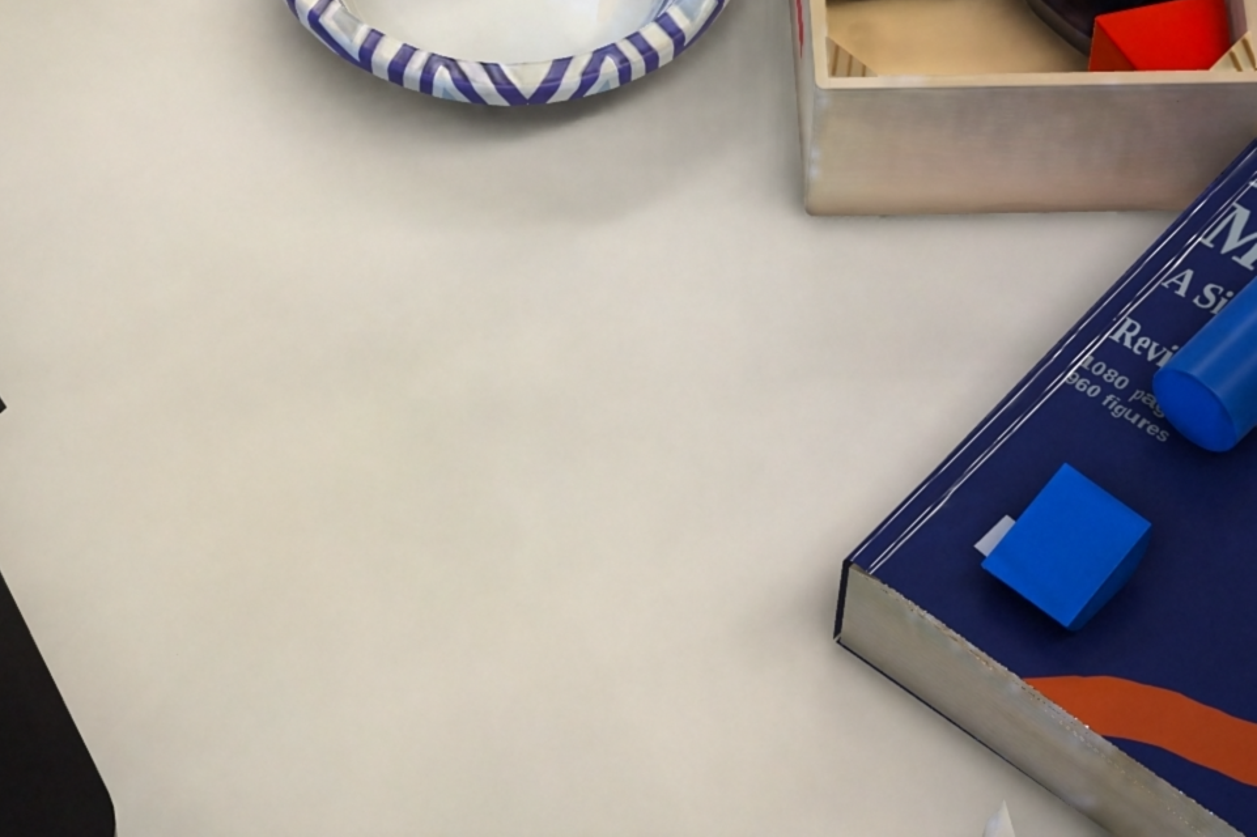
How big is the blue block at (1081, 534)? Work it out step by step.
Physical size ≈ 3.7 cm
Edges: (1032, 603), (1110, 495)
Apparent size = √((1110 - 1032)² + (603 - 495)²) = 133 px
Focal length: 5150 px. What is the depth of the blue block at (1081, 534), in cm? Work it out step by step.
Distance from the camera = focal length · physical size / apparent size = 5150 · 3.7 / 133 = 143.3 cm
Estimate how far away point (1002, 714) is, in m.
1.410
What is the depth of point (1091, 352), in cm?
145.2
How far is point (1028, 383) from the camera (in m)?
1.446
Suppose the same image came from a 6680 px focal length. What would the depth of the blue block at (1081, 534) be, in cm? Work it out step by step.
Distance from the camera = focal length · physical size / apparent size = 6680 · 3.7 / 133 = 185.8 cm
